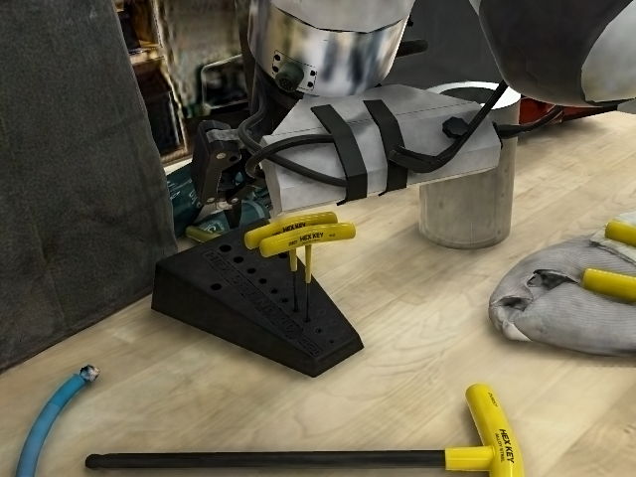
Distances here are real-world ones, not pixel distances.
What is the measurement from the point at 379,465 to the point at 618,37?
0.30 meters

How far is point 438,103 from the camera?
0.37 meters

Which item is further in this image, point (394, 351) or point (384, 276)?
point (384, 276)

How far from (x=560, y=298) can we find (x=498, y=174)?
0.16 m

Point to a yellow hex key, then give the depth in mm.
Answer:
(618, 232), 616 mm

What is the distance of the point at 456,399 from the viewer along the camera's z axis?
49.7 cm

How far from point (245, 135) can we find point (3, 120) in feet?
0.90

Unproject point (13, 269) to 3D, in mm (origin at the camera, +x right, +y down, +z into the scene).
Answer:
(-260, 27, 555)

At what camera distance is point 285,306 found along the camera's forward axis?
577mm

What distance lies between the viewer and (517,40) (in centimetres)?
27.0

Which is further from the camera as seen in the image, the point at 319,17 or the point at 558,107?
the point at 558,107

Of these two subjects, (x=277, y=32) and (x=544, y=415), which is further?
(x=544, y=415)

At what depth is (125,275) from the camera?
2.104 feet

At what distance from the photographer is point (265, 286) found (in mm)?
598

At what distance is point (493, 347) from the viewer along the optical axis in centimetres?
54.8

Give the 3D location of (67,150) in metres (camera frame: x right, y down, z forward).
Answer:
(-0.214, -0.075, 0.555)

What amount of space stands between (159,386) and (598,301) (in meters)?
0.38

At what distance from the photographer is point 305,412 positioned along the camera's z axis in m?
0.50
